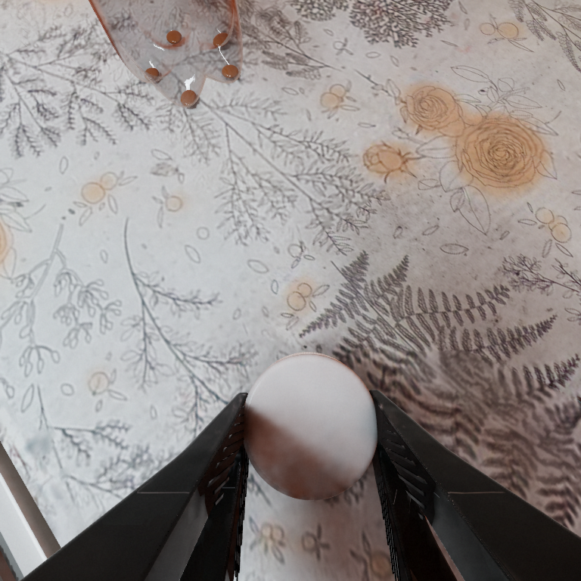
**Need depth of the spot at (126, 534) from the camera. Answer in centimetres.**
4.1

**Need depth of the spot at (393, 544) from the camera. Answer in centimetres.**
6.9

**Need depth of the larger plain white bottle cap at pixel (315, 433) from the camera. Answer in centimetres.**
8.1

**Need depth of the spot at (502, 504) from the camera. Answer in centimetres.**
4.4

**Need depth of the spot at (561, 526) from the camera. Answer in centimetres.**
4.0

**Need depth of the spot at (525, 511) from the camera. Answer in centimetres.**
4.2

